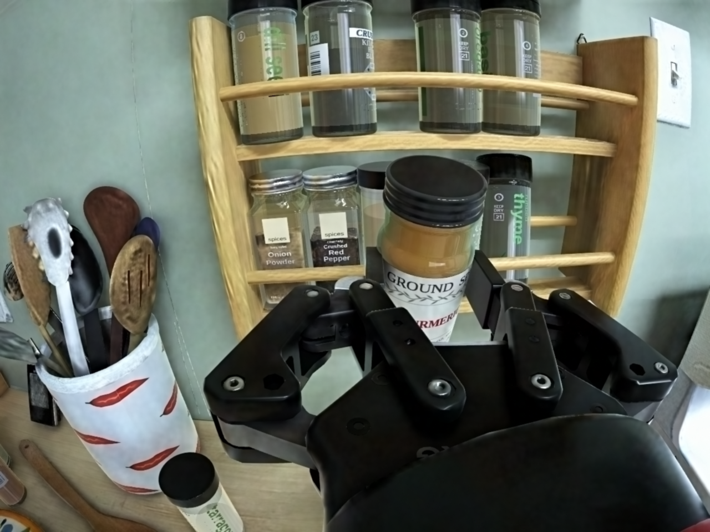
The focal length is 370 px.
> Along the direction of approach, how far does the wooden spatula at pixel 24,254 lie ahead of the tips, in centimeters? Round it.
Roughly 8 centimeters ahead of the tips.
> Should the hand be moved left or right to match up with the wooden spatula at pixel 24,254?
Left, no doubt.
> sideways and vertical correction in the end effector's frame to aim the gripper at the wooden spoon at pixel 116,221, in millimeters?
To center the wooden spoon at pixel 116,221 on the tool axis, the gripper moves 277 millimeters left and 21 millimeters down.
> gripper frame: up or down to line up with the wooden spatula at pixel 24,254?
In gripper coordinates, pointing straight at the wooden spatula at pixel 24,254 requires the gripper to move down.
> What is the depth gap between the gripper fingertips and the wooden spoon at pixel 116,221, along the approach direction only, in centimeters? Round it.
It's 15 centimeters.
